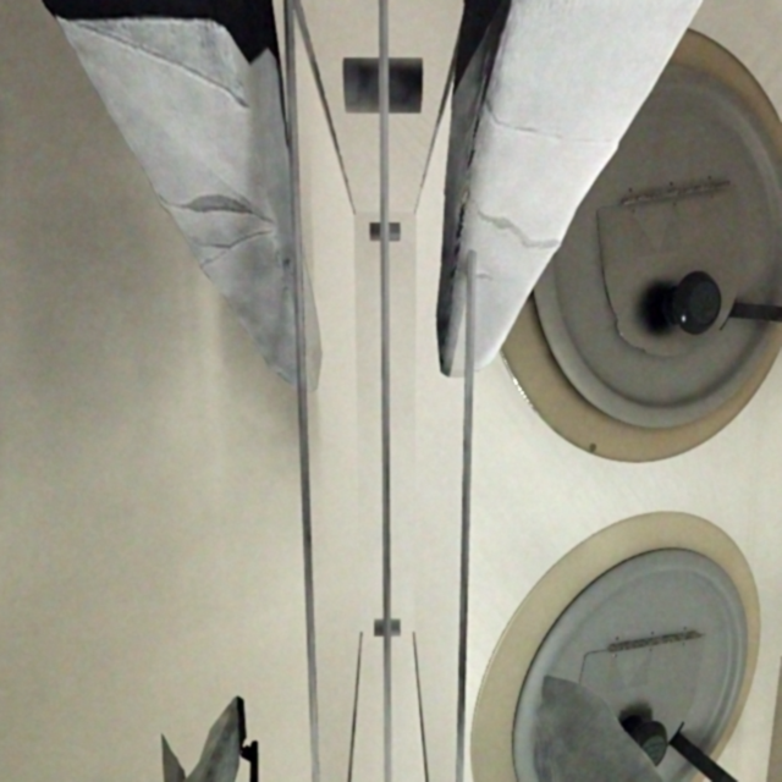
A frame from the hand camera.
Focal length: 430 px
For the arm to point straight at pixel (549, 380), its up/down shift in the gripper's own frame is 0.034 m up.
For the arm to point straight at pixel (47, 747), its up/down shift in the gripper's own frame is 0.145 m down.
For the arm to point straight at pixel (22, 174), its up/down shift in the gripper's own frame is 0.135 m up.
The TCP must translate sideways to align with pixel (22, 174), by 0.161 m to the left.
